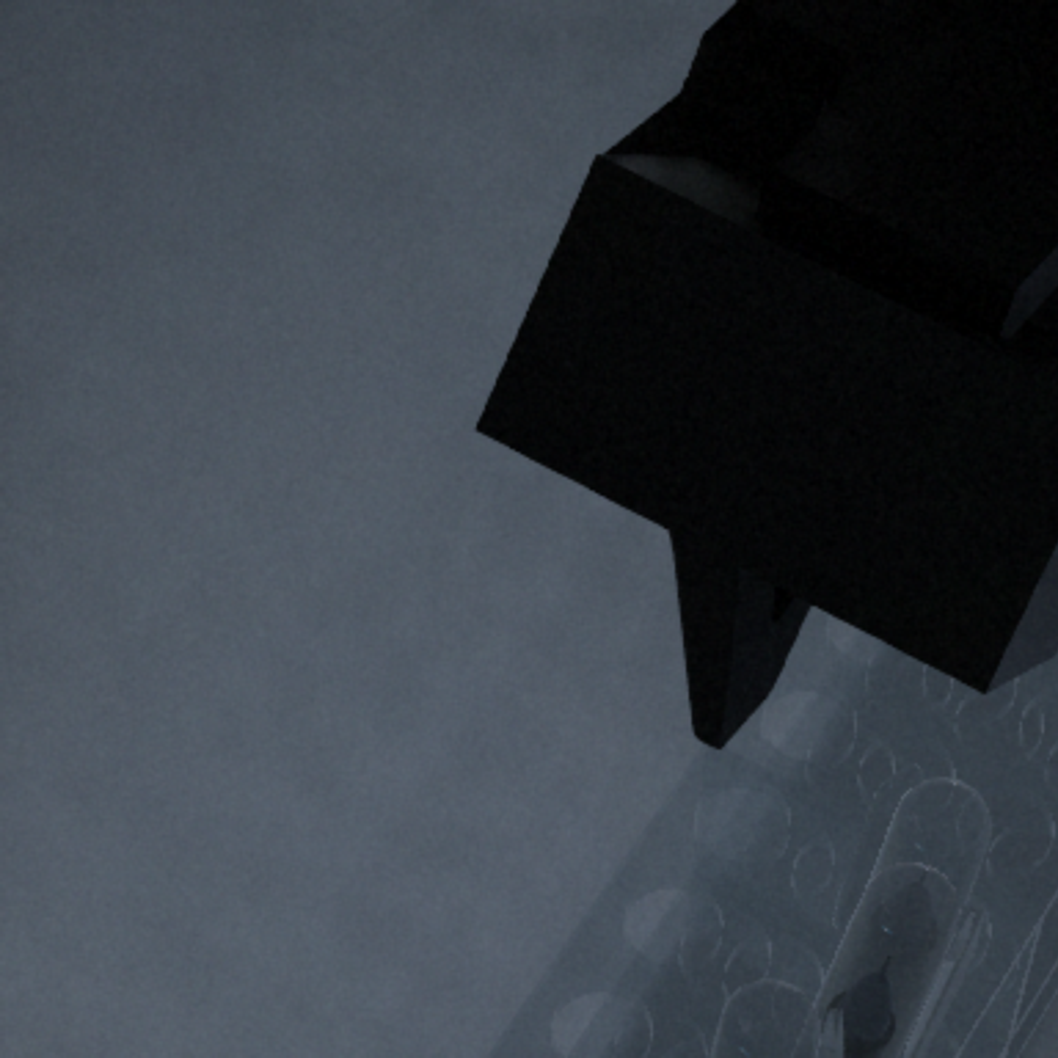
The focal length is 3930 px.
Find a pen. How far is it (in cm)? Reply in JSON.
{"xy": [872, 996], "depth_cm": 41.3}
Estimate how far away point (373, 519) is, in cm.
59.8
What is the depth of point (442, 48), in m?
0.650
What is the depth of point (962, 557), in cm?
27.5
